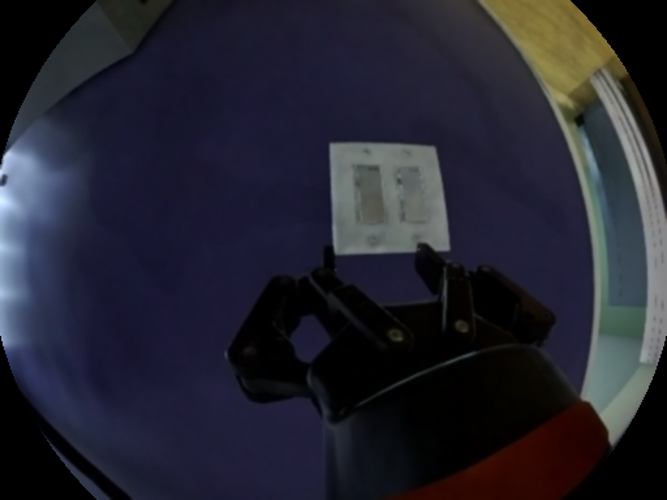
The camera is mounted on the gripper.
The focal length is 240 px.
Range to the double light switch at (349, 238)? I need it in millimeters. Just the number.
235

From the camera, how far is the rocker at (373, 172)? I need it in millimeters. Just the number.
241

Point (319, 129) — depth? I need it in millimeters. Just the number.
252

